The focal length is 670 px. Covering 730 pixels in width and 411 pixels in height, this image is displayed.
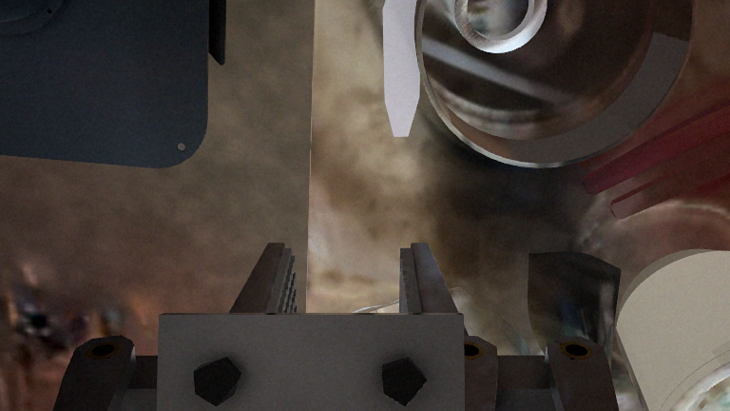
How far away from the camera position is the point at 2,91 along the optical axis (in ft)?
2.994

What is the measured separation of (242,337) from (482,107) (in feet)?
1.041

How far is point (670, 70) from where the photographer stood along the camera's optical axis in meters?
0.331

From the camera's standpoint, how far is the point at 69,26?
0.882m

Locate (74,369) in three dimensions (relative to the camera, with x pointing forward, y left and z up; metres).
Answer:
(0.120, 0.052, -0.029)

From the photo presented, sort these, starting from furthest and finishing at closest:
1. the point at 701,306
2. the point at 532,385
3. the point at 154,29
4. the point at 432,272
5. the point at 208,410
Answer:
the point at 154,29 → the point at 701,306 → the point at 432,272 → the point at 532,385 → the point at 208,410

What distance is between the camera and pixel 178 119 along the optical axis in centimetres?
92.6

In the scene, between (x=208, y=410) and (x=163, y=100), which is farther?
(x=163, y=100)

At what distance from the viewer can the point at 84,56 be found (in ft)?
2.940

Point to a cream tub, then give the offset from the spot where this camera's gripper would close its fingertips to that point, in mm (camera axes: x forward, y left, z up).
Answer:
(662, 354), offset (157, -157, -54)

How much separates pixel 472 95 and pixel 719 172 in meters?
0.142

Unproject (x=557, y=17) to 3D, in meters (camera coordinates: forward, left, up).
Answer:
(0.344, -0.099, 0.096)

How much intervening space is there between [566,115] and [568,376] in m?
0.269

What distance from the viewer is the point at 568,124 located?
1.203 feet

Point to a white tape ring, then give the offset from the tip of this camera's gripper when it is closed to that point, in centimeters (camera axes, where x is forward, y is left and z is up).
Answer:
[520, 31], offset (13.8, -8.0, 10.6)

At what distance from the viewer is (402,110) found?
368 mm

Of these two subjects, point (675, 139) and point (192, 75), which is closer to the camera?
point (675, 139)

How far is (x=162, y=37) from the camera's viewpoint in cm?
88.7

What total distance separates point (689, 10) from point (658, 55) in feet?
0.101
